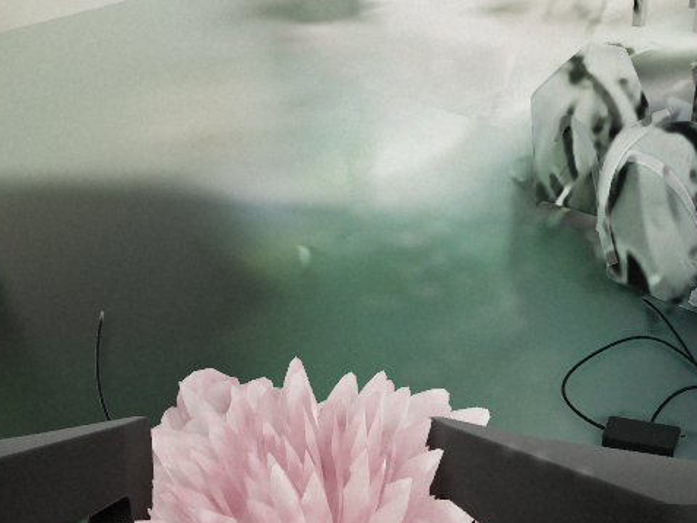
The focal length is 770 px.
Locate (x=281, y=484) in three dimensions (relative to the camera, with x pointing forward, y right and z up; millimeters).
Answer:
(99, -9, -29)

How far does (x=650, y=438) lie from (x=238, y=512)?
1.506 m

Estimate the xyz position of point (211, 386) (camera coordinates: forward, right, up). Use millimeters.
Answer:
(141, -26, -23)

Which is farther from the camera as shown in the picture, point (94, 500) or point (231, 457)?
point (231, 457)

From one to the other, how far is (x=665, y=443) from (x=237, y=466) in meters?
1.504

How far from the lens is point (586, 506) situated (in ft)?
0.186

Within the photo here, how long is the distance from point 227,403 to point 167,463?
1.9 centimetres

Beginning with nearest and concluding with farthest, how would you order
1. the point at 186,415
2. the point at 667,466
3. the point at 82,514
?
1. the point at 667,466
2. the point at 82,514
3. the point at 186,415

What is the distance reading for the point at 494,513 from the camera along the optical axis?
3.15 inches

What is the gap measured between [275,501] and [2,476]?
0.143ft

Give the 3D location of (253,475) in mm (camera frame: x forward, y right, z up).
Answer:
(106, -13, -30)

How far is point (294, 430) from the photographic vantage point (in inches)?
4.50

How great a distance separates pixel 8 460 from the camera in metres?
0.067

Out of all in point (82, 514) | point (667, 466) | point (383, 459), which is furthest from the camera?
point (383, 459)

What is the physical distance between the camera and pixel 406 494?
9.5cm

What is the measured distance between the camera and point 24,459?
70 millimetres

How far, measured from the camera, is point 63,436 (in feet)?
0.278

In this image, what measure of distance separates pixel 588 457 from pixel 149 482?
7.3cm

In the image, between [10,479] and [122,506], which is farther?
[122,506]

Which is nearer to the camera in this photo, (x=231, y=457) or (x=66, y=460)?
(x=66, y=460)

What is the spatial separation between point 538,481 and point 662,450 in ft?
5.034

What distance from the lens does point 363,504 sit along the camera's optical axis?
0.343 ft

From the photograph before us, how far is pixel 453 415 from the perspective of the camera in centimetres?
12.8
